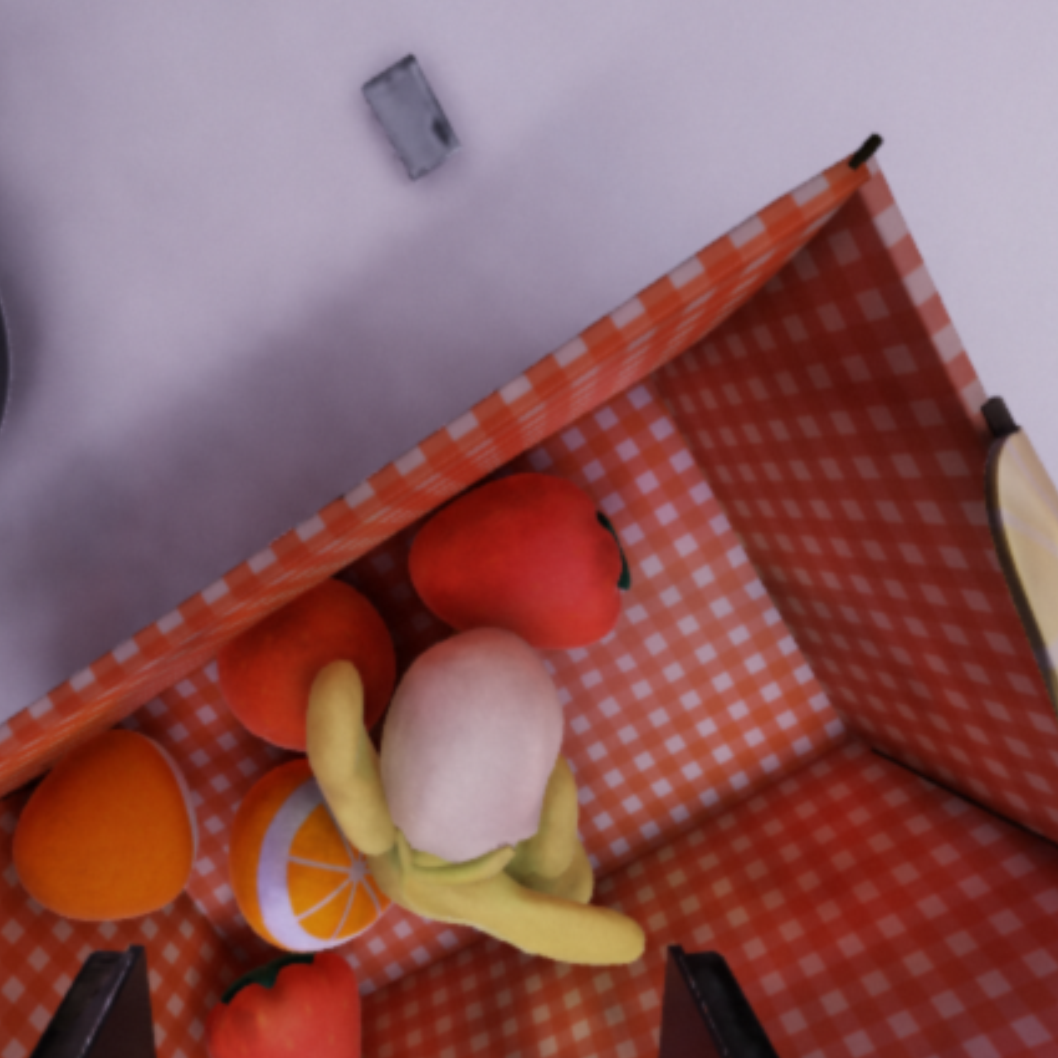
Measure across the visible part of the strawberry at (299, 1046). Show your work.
True span ≈ 4.4 cm
Edges: (207, 1046), (360, 1046)
Span in the image = 360 - 207 = 153 px
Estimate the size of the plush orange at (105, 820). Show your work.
True span ≈ 5.0 cm
Edges: (105, 731), (105, 920)
Span in the image = 920 - 731 = 189 px
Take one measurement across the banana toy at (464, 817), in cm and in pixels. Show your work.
True span ≈ 5.6 cm
Edges: (365, 853), (574, 778)
Span in the image = √((574 - 365)² + (853 - 778)²) = 222 px
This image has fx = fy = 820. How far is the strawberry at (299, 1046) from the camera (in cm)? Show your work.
Distance from the camera = focal length × true span / span in the image = 820 × 4.4 / 153 = 23.6 cm
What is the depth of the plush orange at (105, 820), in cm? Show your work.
Distance from the camera = focal length × true span / span in the image = 820 × 5.0 / 189 = 21.7 cm
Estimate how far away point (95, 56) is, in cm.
21.3
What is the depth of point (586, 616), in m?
0.192
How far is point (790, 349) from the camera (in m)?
0.163
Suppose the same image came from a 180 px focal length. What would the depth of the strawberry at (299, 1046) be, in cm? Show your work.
Distance from the camera = focal length × true span / span in the image = 180 × 4.4 / 153 = 5.2 cm
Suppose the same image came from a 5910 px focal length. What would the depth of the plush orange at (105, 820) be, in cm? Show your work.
Distance from the camera = focal length × true span / span in the image = 5910 × 5.0 / 189 = 156.3 cm
